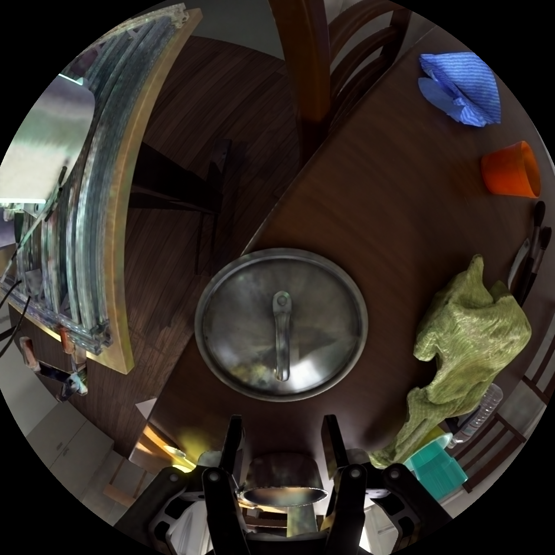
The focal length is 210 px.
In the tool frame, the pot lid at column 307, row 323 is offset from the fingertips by 3 centimeters right, 2 centimeters up and 10 centimeters forward.
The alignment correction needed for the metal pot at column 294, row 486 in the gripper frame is 2 centimeters right and 23 centimeters down.
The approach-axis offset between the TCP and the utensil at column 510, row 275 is 10 centimeters.
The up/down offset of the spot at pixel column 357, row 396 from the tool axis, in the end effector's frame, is 10 centimeters down.
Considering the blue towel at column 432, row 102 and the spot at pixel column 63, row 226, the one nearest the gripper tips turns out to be the spot at pixel column 63, row 226.
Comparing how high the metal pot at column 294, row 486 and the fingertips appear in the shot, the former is lower.
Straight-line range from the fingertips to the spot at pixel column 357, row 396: 19 centimeters.
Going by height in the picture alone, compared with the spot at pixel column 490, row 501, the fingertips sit higher.
